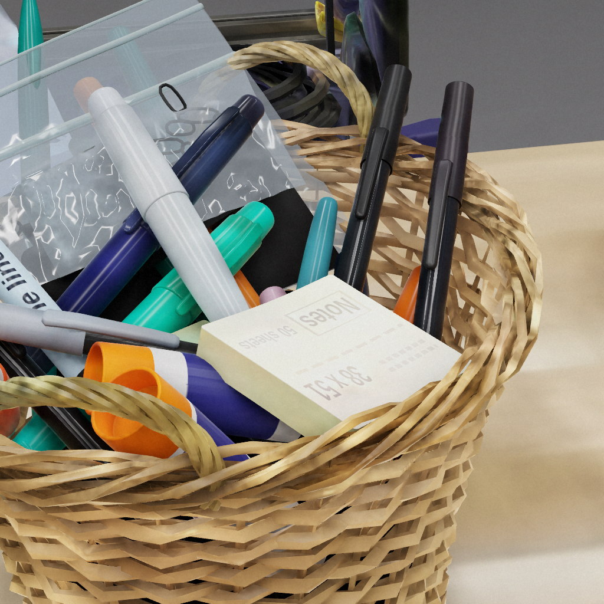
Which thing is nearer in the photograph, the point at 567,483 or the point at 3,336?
the point at 3,336

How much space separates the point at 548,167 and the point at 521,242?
0.339m

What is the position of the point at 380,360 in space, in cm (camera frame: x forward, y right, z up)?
(36.4, 1.9, -1.4)

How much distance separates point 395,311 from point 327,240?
2.7 cm

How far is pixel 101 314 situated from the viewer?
416 millimetres

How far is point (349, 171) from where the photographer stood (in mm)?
454

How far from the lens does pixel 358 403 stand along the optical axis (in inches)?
13.63

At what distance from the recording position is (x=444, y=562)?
0.420 m

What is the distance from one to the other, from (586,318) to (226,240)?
0.225m

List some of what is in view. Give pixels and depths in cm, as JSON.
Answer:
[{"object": "pointed green pen", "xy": [29, 21], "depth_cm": 43.5}, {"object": "grey marker", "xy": [190, 233], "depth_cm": 38.9}, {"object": "black pen", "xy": [442, 242], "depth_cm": 40.8}]

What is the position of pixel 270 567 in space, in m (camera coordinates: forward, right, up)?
(0.350, -0.007, -0.061)

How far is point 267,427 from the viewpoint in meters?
0.365

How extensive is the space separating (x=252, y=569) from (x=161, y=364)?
0.052m

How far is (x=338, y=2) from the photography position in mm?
1063

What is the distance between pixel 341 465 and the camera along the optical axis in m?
0.325

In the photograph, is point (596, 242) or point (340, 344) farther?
point (596, 242)

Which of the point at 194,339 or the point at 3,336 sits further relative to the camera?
the point at 194,339

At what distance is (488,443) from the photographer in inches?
20.47
